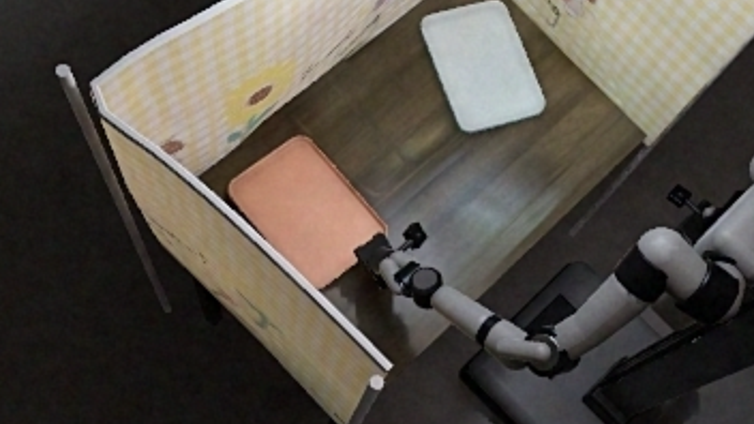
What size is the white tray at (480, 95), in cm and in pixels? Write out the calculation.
Actual size: about 30.1 cm
Edge pixels: (460, 6), (505, 121)
Size in the image = sqrt((505 - 460)^2 + (121 - 6)^2) = 123 px
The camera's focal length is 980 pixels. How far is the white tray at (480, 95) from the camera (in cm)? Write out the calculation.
Depth = focal length * actual size / size in the image = 980 * 30.1 / 123 = 239.8 cm
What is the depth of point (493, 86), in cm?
224.8
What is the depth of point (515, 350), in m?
1.680
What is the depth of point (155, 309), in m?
2.722
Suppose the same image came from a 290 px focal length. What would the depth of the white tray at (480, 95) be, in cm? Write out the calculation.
Depth = focal length * actual size / size in the image = 290 * 30.1 / 123 = 71.0 cm
